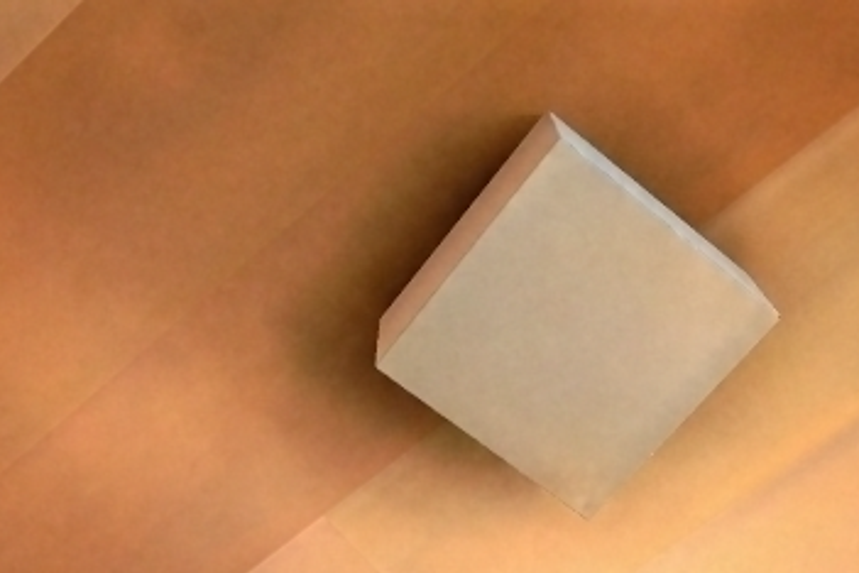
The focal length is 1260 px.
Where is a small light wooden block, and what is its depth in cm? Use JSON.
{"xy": [561, 346], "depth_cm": 12.8}
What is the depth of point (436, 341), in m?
0.127
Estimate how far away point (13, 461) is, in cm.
15.1
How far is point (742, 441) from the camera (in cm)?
14.9
